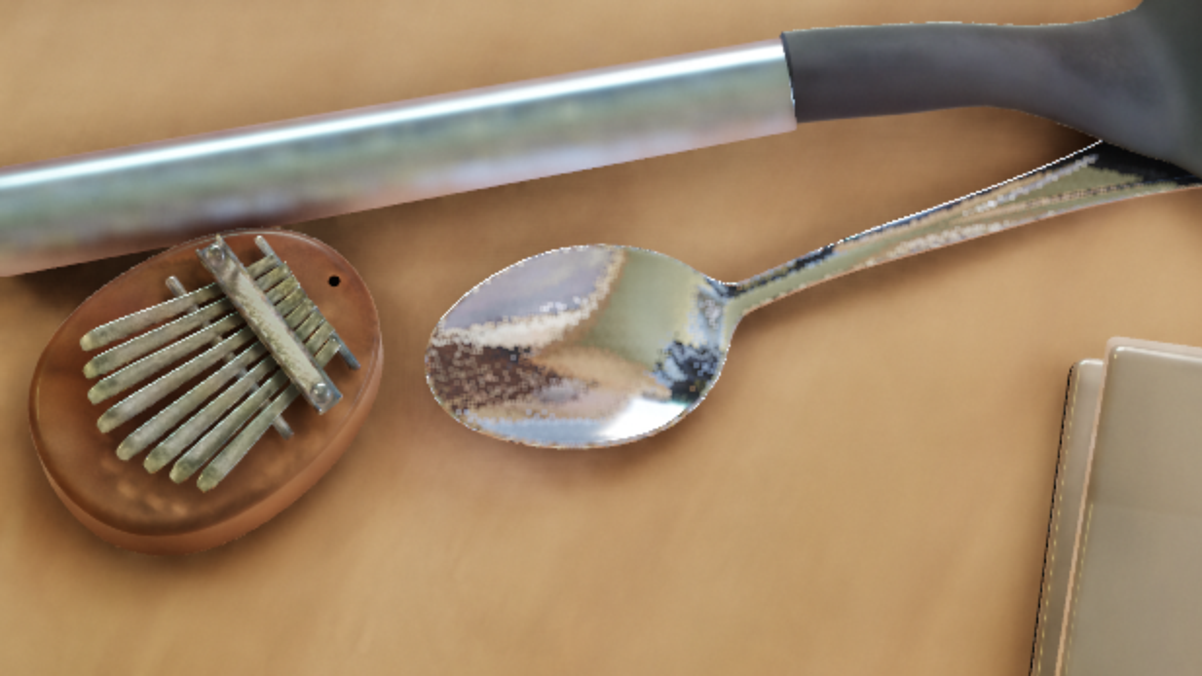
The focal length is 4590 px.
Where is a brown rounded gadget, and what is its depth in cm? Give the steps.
Position in the image: (287, 324)
Edges: (54, 490), (364, 284)
Apparent span = sqrt((364 - 54)**2 + (490 - 284)**2) = 372 px
True span ~ 7.1 cm
Distance from the camera = focal length * true span / apparent span = 4590 * 7.1 / 372 = 87.6 cm
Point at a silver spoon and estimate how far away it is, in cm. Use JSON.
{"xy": [641, 318], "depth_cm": 89.3}
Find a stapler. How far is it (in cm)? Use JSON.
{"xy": [1136, 526], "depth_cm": 83.1}
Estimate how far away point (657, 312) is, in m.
0.893
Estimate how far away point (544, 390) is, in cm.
88.1
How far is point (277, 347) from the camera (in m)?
0.867
